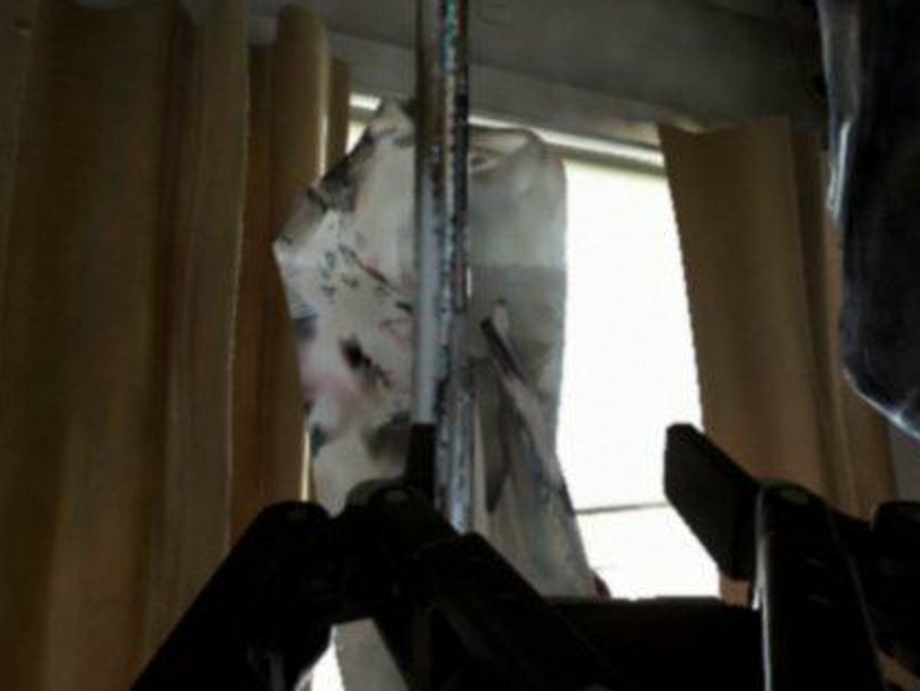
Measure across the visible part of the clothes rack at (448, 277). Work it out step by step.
True size ≈ 2.5 cm
Edges: (412, 215), (469, 215)
Size in the image = 469 − 412 = 57 px
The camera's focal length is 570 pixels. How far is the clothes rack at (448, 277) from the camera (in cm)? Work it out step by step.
Depth = focal length × true size ÷ size in the image = 570 × 2.5 ÷ 57 = 25.0 cm
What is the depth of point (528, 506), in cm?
19.0
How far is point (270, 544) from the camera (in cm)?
9.8
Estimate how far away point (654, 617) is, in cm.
8.5
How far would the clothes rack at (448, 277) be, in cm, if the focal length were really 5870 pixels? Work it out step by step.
Depth = focal length × true size ÷ size in the image = 5870 × 2.5 ÷ 57 = 257.5 cm
